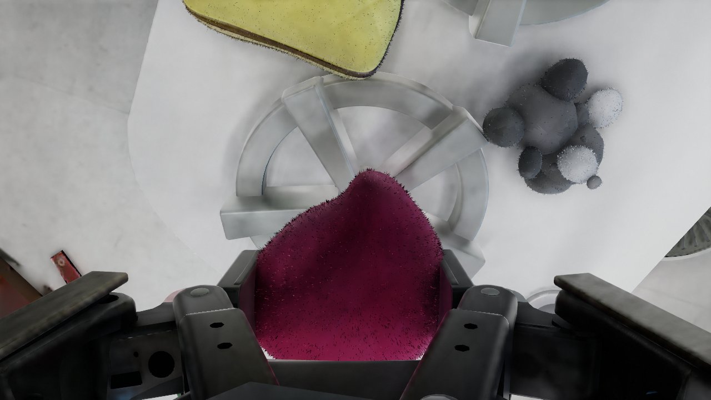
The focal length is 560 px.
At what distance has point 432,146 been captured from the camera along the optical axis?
0.26m

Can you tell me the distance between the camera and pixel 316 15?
0.20m

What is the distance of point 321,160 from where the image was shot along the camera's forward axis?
0.26m

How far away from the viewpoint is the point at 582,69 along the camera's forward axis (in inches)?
9.62

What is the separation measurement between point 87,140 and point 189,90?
58.4cm

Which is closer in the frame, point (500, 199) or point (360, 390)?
point (360, 390)

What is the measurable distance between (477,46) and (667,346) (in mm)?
192

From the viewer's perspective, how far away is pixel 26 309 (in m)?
0.10

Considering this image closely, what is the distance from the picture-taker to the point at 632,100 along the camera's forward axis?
0.27 meters

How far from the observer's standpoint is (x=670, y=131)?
0.28m

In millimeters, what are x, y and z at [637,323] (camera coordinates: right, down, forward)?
(50, 22, 99)

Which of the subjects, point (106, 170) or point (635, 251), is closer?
point (635, 251)

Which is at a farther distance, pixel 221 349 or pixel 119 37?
pixel 119 37

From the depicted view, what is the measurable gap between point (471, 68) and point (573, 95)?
0.05 m

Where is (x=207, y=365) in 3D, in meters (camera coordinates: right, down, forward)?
(-0.022, 0.025, 0.083)

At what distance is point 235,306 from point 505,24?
0.16 metres

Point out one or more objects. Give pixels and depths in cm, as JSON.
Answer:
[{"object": "pink beet plushie", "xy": [341, 302], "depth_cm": 13.9}, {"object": "small grey plushie", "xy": [556, 148], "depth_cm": 25.5}]

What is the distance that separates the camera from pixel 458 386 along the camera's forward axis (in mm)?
78
